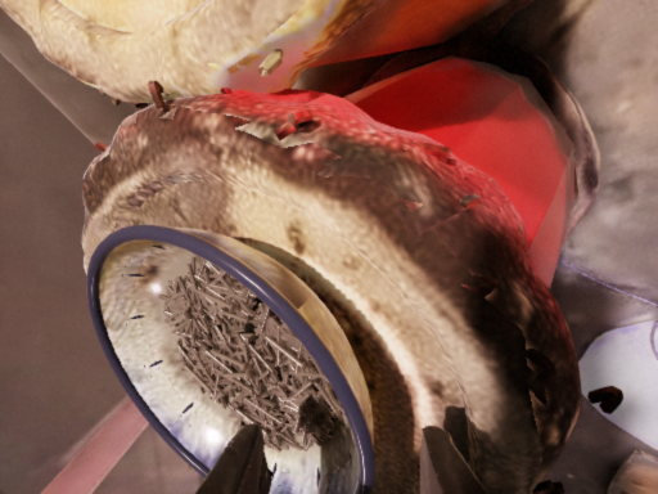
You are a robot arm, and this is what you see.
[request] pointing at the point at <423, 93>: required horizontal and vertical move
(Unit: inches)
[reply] Right by 1.4 in / up by 2.1 in
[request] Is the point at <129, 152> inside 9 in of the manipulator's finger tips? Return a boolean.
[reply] True
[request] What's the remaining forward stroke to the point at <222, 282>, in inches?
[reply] 1.2 in
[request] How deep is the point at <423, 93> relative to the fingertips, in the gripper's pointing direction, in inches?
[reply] 5.6 in
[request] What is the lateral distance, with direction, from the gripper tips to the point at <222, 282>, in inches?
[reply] Left by 1.3 in
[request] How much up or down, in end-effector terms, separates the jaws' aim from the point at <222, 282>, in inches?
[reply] Up by 0.9 in
